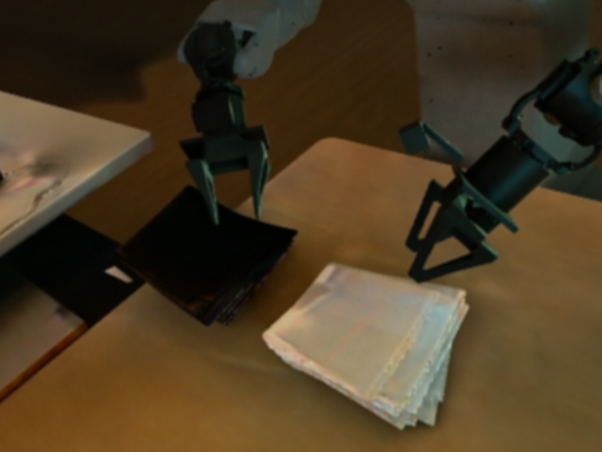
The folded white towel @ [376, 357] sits 0.640 meters from the camera.
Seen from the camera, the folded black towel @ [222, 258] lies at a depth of 0.753 meters.
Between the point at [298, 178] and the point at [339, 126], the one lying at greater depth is the point at [339, 126].
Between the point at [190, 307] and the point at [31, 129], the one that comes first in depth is the point at [190, 307].
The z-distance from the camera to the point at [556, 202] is 0.877 meters.
